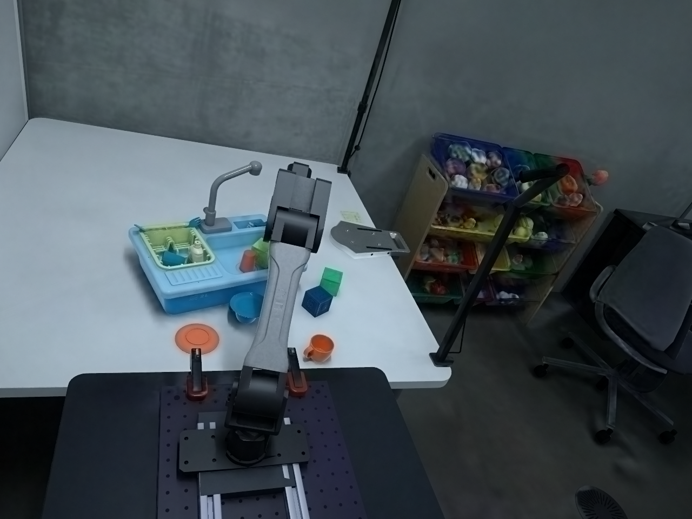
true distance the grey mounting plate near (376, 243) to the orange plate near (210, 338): 0.7 m
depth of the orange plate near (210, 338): 1.1 m
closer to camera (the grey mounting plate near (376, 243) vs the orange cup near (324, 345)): The orange cup
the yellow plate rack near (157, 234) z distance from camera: 1.2 m
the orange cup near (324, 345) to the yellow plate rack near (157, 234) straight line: 0.5 m
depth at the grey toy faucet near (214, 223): 1.3 m
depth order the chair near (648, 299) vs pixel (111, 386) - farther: The chair near (648, 299)
